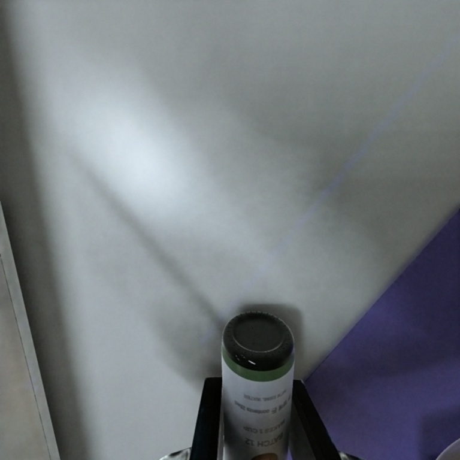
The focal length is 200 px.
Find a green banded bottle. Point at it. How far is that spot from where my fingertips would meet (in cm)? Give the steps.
Where the fingertips would meet: at (253, 400), depth ≈ 8.3 cm
Green banded bottle: at (253, 339), depth ≈ 6.5 cm
Forward = object depth − fingertip depth = 6.5 − 8.3 = -1.8 cm
Right of the fingertips ≈ -0.2 cm
Down from the fingertips ≈ -3.4 cm
Straight-line distance = √(forward² + right² + down²) = √((-1.8)² + (-0.2)² + (-3.4)²) = 3.9 cm
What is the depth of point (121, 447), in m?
0.102
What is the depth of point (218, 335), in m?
0.087
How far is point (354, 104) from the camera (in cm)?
6.7
